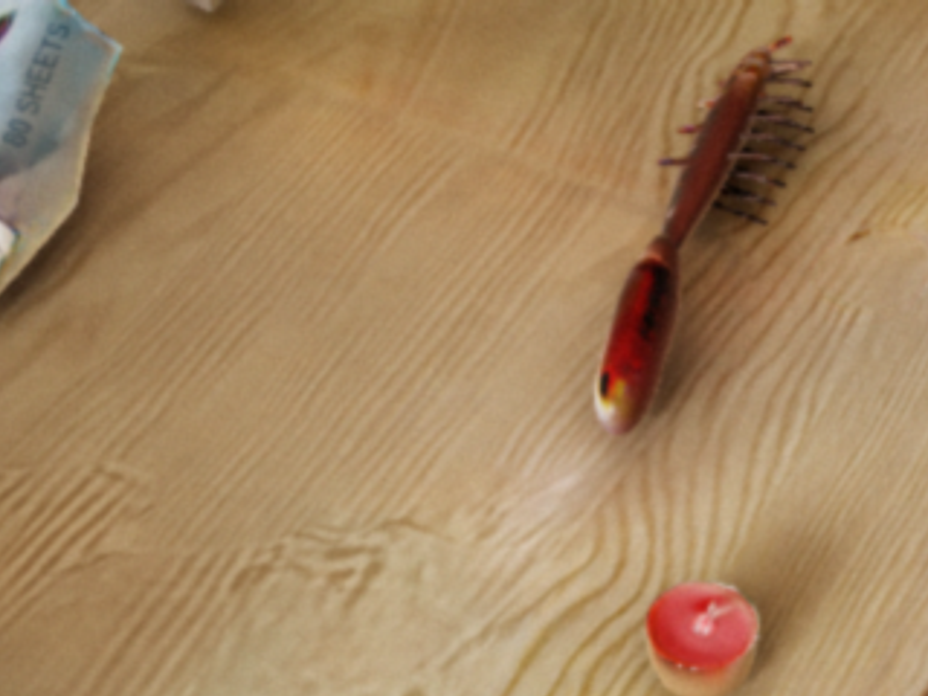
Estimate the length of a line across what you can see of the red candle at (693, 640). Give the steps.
Actual size ≈ 3.4 cm
Edge pixels: (646, 640), (756, 640)
Size in pixels = 756 − 646 = 110 px
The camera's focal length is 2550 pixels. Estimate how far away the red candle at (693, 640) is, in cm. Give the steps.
Depth = focal length × actual size ÷ size in pixels = 2550 × 3.4 ÷ 110 = 78.8 cm
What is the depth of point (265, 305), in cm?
90.8
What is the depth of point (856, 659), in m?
0.806
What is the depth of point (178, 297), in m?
0.911
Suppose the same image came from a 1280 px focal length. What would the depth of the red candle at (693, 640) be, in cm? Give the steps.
Depth = focal length × actual size ÷ size in pixels = 1280 × 3.4 ÷ 110 = 39.6 cm
